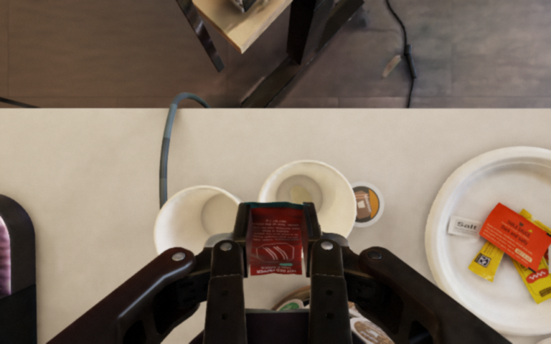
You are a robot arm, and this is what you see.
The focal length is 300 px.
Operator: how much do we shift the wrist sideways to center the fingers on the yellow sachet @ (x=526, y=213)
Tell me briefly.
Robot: About 12.2 inches right, I think.
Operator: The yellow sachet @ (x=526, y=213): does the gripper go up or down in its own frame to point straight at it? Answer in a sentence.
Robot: In the gripper frame, pointing straight at the yellow sachet @ (x=526, y=213) requires the gripper to move down.
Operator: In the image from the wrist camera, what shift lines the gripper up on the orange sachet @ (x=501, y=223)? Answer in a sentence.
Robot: Translate 10.8 inches right and 4.5 inches down.
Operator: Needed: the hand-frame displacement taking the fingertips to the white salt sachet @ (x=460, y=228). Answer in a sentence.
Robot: Move the gripper 9.0 inches right, 4.8 inches down and 6.8 inches forward.
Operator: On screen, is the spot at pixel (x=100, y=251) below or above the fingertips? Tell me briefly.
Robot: In the picture, the spot at pixel (x=100, y=251) is below the fingertips.
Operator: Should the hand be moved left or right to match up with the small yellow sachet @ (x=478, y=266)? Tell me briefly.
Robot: Right!
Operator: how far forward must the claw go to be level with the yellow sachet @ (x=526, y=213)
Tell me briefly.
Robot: 7.0 inches forward.
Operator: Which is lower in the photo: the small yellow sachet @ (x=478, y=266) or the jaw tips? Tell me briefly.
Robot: In the photo, the small yellow sachet @ (x=478, y=266) appears lower than the jaw tips.
